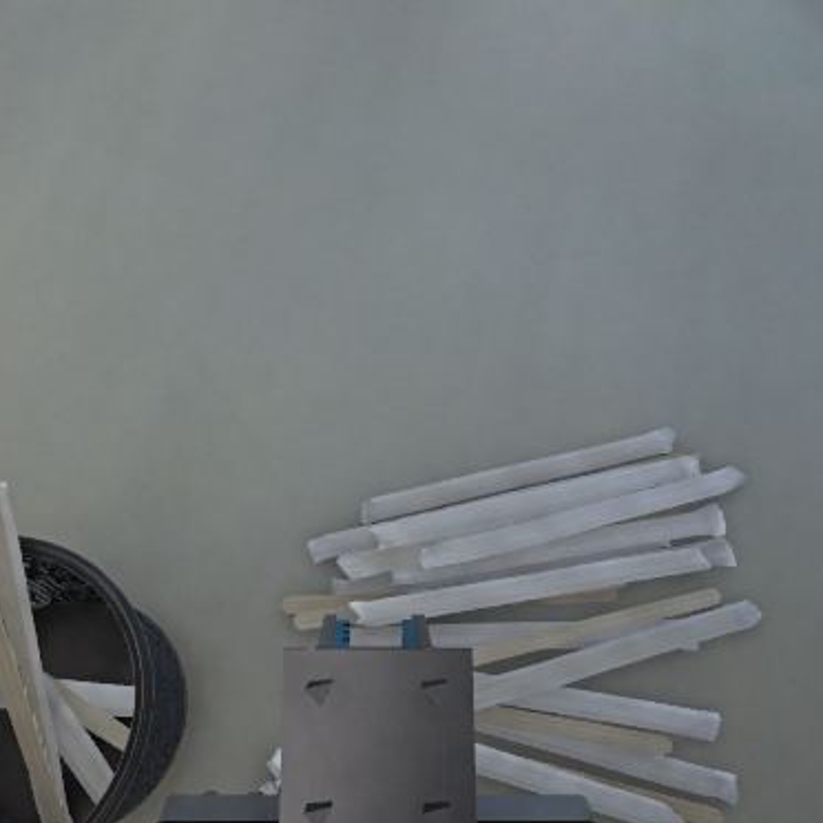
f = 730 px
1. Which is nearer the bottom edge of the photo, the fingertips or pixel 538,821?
Pixel 538,821.
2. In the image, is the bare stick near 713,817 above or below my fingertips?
Below.
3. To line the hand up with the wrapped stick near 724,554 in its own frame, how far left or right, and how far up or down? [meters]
0.153 m right and 0.018 m down.
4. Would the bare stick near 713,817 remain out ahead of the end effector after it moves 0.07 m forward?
No.
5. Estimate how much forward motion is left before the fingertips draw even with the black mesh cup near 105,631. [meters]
0.069 m.
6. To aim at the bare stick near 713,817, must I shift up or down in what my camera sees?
Down.
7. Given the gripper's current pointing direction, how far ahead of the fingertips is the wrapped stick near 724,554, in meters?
0.106 m.
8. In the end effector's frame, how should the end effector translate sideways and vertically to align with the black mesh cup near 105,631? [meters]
0.105 m left and 0.035 m down.
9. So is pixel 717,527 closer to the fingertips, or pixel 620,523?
Pixel 620,523.
